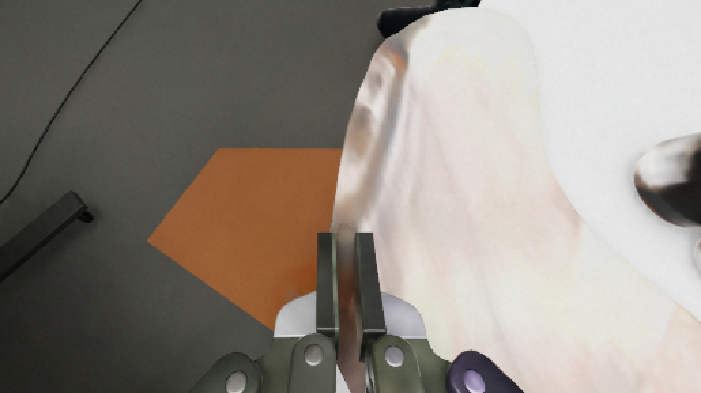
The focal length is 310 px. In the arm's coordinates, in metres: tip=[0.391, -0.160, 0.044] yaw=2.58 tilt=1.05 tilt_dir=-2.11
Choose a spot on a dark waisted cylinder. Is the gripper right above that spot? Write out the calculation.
Dark waisted cylinder: pixel (696, 169)
Going straight down, the gripper lands at: (342, 268)
Offset right in the picture ≈ 0.216 m
Offset up in the picture ≈ 0.052 m
Picture right, in the arm's axes = (cos(yaw), sin(yaw)) = (cos(2.58), sin(2.58)) = (-0.846, 0.533)
Picture up, in the arm's axes = (-sin(yaw), cos(yaw)) = (-0.533, -0.846)
Move = offset right * picture right + offset up * picture up = 0.216 * (-0.846, 0.533) + 0.052 * (-0.533, -0.846) = (-0.210, 0.071) m
Goal = tip + move = (0.391, -0.160) + (-0.210, 0.071) = (0.181, -0.089) m
Distance to move = sqrt((-0.210)^2 + 0.071^2) = 0.222 m
Lined up (within 0.02 m)? 0.222 >= 0.02, so no
